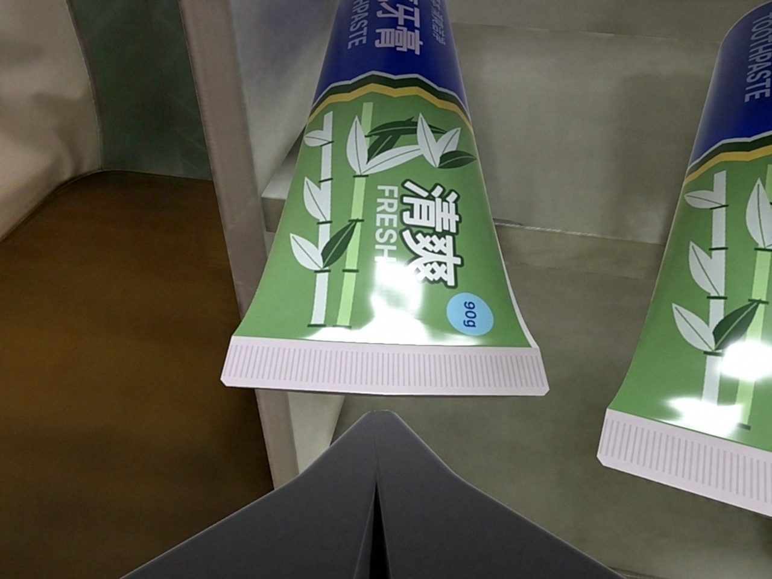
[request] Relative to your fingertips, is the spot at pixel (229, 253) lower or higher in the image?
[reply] In the image, the spot at pixel (229, 253) appears higher than the fingertips.
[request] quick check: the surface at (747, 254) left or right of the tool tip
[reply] I'm going with right.
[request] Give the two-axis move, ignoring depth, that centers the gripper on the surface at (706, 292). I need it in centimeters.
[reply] Roughly 5.8 cm right and 1.3 cm up.
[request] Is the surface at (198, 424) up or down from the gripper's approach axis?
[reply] Move the gripper down.
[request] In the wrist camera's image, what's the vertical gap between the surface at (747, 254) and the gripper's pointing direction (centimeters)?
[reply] Offset is 1.9 cm up.
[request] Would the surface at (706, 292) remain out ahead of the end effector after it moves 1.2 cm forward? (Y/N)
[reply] Y.
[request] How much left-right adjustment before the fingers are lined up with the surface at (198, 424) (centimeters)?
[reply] Maybe 9.2 cm left.
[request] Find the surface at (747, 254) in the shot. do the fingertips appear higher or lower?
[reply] In the shot, the fingertips appear lower than the surface at (747, 254).
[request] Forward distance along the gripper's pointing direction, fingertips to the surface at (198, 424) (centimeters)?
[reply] 19.4 cm.
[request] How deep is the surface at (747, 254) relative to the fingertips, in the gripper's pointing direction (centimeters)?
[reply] Still 3.3 cm.
